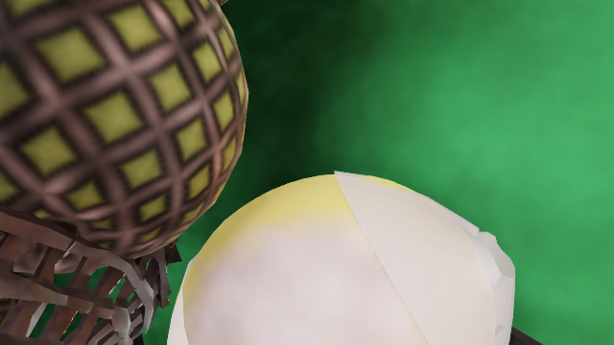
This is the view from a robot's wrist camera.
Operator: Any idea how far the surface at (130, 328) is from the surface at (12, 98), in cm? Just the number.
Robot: 6.0
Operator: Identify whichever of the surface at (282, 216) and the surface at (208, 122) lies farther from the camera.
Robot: surface at (282, 216)
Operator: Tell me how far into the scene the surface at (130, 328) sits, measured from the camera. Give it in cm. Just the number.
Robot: 9.4
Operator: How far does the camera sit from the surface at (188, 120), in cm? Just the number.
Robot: 6.7
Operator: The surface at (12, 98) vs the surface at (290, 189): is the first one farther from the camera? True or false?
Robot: False
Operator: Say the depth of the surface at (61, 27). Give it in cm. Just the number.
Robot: 5.5
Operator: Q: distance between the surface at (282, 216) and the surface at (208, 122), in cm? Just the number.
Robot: 3.0
